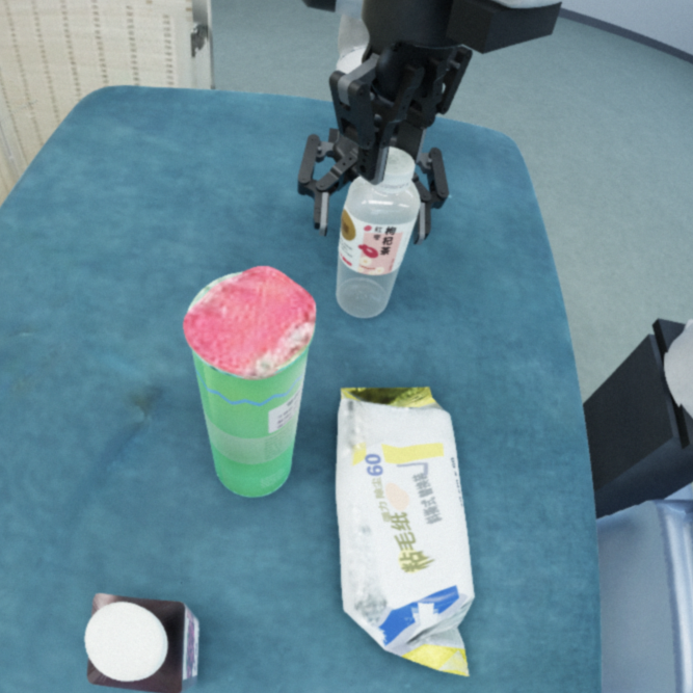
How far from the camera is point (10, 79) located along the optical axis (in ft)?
2.65

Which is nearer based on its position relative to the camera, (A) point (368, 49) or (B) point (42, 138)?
(A) point (368, 49)

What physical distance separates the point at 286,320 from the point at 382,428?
18.3 cm

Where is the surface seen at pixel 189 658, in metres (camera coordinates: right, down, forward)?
(-0.093, 0.191, 0.275)

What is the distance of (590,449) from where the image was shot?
0.69m

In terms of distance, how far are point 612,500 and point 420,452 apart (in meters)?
0.45

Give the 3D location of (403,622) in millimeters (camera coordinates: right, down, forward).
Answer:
(44, 200, 349)

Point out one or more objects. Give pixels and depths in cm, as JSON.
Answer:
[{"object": "clear bottle", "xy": [391, 212], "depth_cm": 42.0}, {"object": "green chip can", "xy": [254, 437], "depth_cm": 32.2}]

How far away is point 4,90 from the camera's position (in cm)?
83.0

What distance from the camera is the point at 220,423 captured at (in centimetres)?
31.4

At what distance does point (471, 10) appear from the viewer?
236 millimetres

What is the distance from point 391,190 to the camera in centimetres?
41.2

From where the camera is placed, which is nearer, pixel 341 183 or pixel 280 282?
pixel 280 282

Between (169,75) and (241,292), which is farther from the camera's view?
(169,75)

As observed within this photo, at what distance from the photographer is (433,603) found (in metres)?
0.34

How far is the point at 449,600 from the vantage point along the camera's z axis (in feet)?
1.14

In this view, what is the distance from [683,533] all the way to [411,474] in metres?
0.36

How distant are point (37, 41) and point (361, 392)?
0.86m
